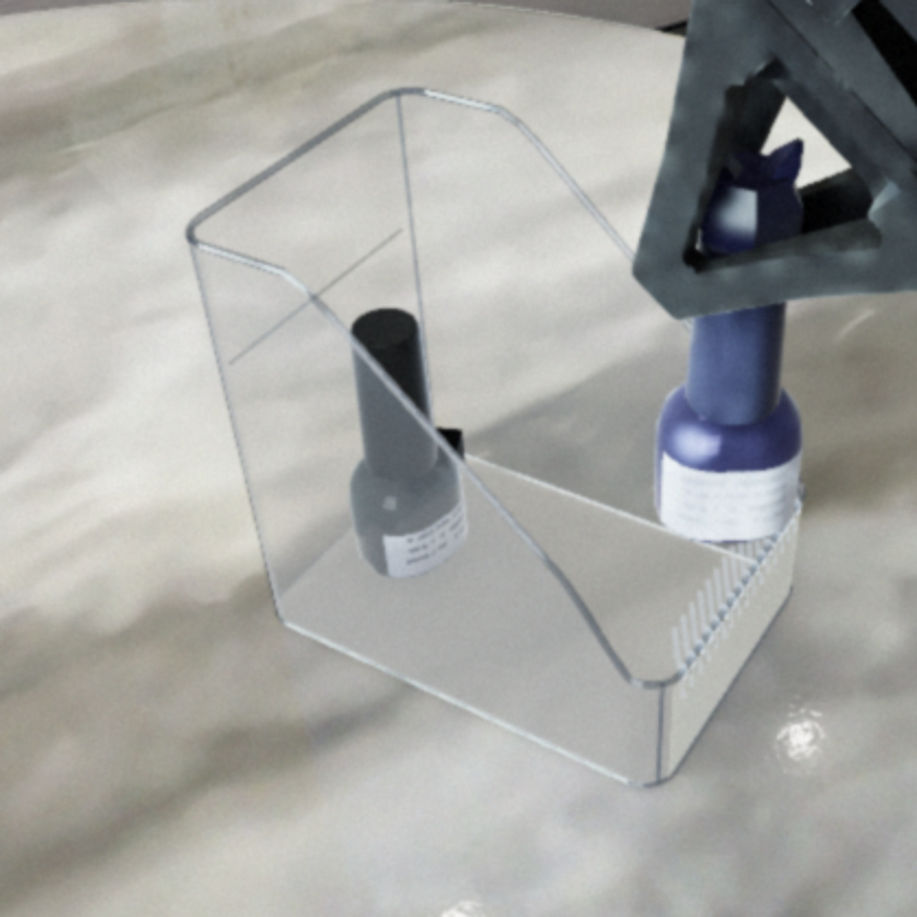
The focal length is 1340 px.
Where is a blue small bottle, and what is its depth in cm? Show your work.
Pixel: (758, 471)
Opposite edges: (654, 459), (800, 469)
Span in pixels = sqrt((800 - 654)^2 + (469 - 459)^2) = 146 px
Real span ≈ 3.3 cm
Distance from the camera = focal length * real span / span in pixels = 1340 * 3.3 / 146 = 30.3 cm
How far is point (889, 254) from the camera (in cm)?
22.1
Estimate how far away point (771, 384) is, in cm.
28.4
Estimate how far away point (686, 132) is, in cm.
23.5
